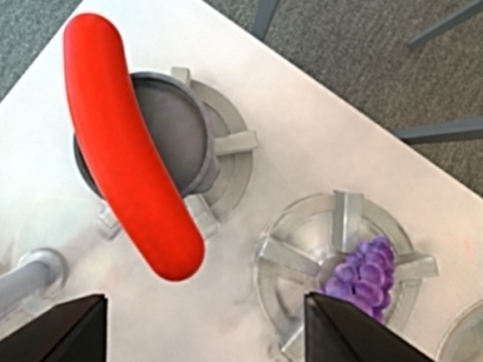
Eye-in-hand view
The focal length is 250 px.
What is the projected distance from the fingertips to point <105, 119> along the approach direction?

1.4 centimeters

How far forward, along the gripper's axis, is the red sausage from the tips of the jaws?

1.4 centimeters

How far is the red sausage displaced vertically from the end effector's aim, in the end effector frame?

6.0 centimeters up

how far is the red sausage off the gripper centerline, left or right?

3.2 centimeters left

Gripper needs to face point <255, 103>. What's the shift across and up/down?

3.5 centimeters right and 9.7 centimeters up

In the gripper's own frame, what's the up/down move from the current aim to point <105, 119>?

6.2 centimeters up

